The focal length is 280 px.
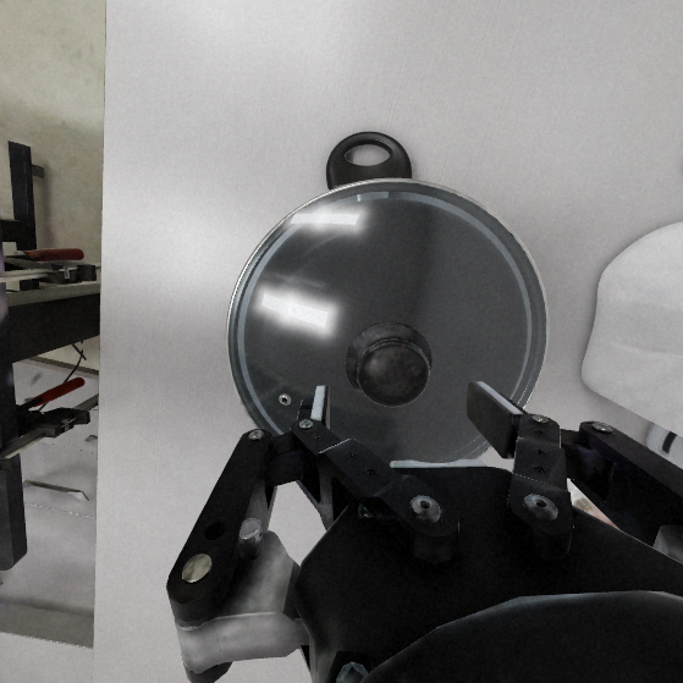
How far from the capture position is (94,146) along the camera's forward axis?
1.052m

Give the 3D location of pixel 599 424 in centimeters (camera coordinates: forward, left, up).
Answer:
(10.6, -9.3, -3.0)

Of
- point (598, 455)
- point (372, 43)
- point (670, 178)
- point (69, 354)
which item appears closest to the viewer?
point (598, 455)

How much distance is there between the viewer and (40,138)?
104.3 cm

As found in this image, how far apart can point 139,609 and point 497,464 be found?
23.57 inches

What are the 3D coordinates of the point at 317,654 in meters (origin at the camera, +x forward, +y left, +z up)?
(0.049, 0.004, -0.053)

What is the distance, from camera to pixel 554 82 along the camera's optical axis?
0.852 ft

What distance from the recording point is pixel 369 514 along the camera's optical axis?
7.5 cm

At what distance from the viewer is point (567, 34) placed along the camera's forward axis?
0.250m

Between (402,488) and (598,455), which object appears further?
(598,455)

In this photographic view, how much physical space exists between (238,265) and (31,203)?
1363 millimetres

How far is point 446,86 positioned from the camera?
0.851ft

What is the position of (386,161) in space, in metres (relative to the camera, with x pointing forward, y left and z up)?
(0.261, -0.041, 0.169)

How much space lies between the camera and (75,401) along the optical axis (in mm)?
1054

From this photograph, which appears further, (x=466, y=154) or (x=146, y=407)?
(x=146, y=407)

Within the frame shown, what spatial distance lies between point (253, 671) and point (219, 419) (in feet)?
1.615

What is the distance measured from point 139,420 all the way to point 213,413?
9.7 cm

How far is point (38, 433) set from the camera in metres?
0.349

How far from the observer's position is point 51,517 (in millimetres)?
674

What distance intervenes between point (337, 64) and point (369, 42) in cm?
3.3

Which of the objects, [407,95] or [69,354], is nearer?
[407,95]

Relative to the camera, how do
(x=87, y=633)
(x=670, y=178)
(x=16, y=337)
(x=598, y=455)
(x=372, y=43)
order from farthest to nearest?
(x=87, y=633)
(x=16, y=337)
(x=670, y=178)
(x=372, y=43)
(x=598, y=455)
